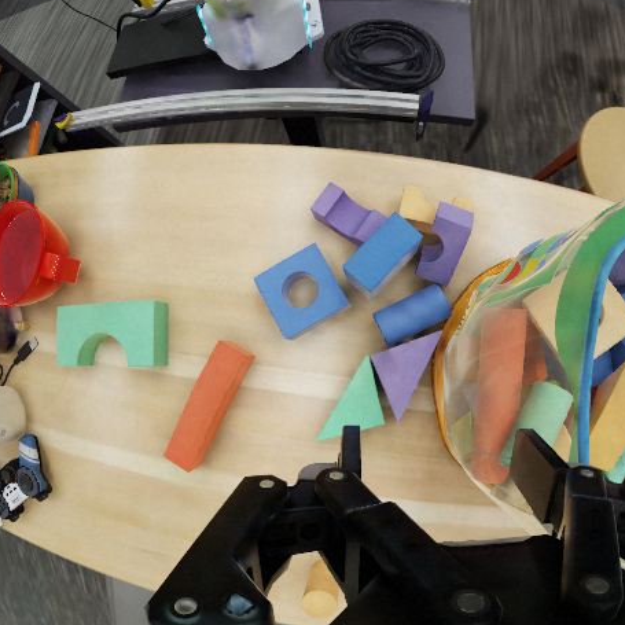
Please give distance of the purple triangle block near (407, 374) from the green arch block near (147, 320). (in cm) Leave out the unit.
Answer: 29.2
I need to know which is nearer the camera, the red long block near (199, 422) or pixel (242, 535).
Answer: pixel (242, 535)
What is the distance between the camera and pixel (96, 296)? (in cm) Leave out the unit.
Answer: 51.9
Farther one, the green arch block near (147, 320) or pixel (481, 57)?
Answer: pixel (481, 57)
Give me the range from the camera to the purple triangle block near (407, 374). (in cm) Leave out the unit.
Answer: 41.7
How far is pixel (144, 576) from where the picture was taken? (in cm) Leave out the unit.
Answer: 47.9
